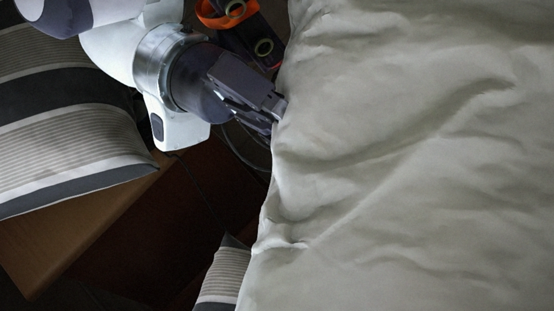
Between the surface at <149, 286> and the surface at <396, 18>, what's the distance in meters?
1.00
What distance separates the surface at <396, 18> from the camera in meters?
0.59
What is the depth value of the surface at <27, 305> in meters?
1.27
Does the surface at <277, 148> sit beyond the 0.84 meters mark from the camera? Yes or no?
No
